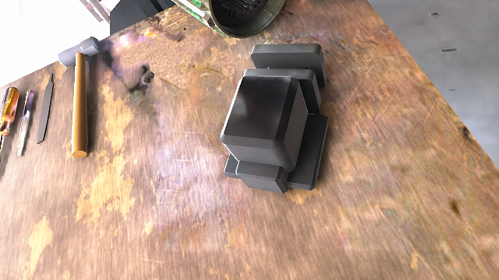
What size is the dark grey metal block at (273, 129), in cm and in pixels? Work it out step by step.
Real size ≈ 20.2 cm
Opposite edges: (262, 189), (291, 43)
Apparent size = sqrt((291 - 262)^2 + (189 - 43)^2) = 149 px
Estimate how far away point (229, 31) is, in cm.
54.9
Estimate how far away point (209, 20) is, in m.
0.51
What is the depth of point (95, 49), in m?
0.71
